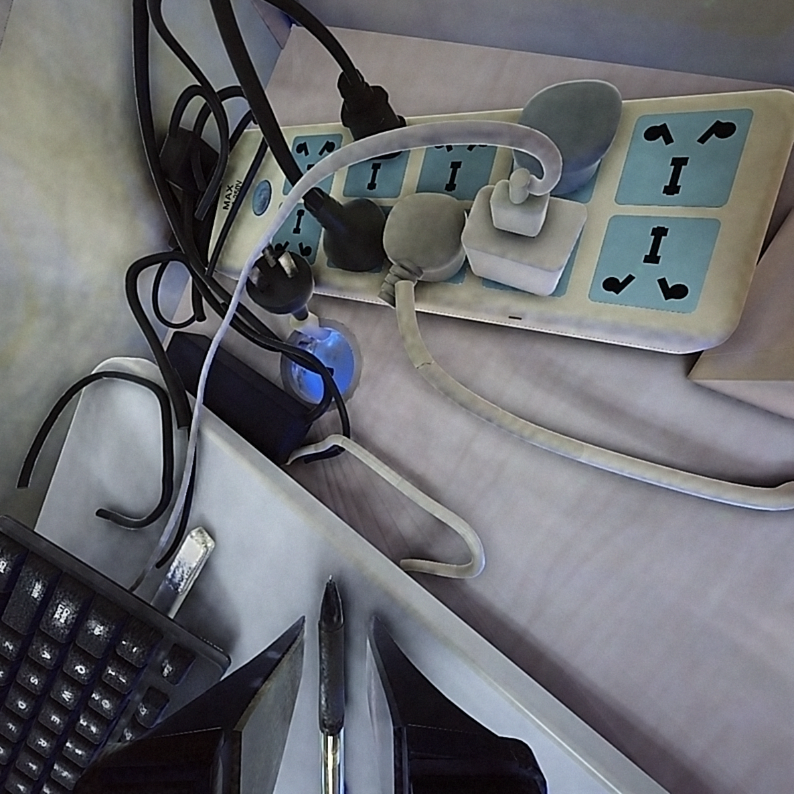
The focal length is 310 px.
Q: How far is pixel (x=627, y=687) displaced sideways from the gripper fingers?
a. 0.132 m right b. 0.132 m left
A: a. 0.132 m right
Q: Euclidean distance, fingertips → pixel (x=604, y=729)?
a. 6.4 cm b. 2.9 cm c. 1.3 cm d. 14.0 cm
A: d. 14.0 cm
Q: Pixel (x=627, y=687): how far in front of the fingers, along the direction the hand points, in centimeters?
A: 1.4 cm
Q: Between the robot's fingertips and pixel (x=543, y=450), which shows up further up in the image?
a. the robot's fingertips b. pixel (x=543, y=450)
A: b. pixel (x=543, y=450)
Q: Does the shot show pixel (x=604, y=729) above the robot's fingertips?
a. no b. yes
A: a. no
